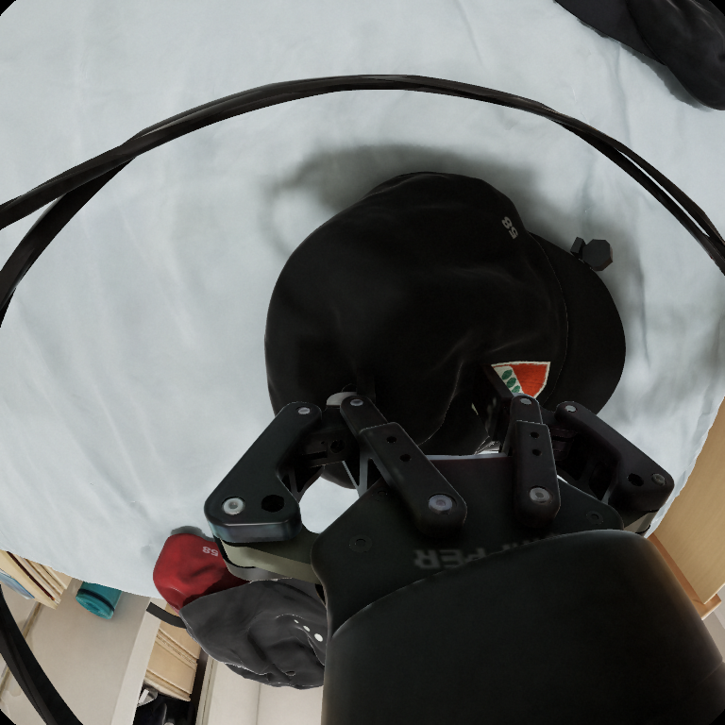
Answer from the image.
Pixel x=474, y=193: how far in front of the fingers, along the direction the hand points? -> 4.2cm from the fingertips.
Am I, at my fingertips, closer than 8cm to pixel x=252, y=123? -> no
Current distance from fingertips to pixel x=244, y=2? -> Close to 27.4cm.
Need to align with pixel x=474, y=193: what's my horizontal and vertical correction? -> It needs 3.3cm to the right and 9.6cm up.
